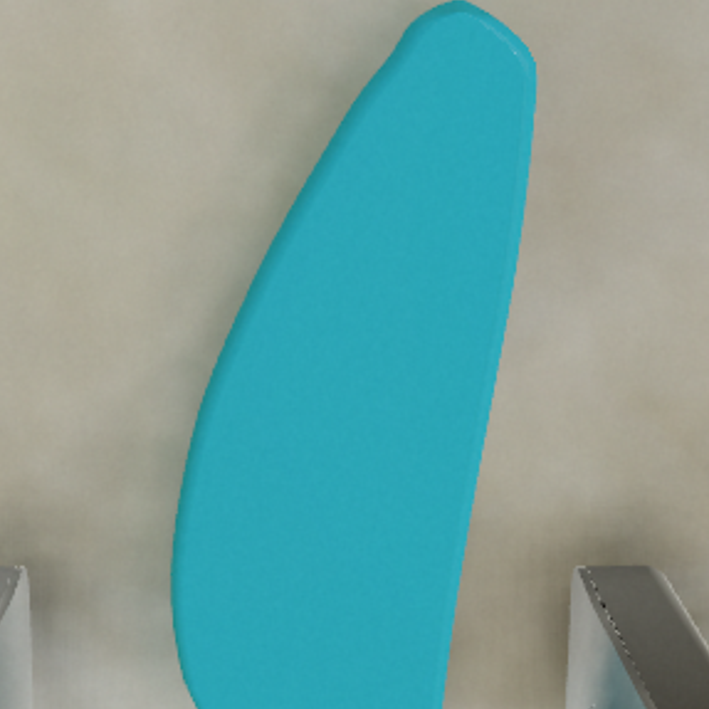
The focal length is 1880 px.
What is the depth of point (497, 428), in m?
0.146
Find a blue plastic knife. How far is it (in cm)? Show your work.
Location: (324, 478)
Edge pixels: (210, 378), (488, 422)
Apparent size = √((488 − 210)² + (422 − 378)²) = 281 px
Actual size ≈ 2.1 cm
Distance from the camera = focal length × actual size / apparent size = 1880 × 2.1 / 281 = 14.0 cm
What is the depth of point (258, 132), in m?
0.134
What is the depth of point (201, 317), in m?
0.141
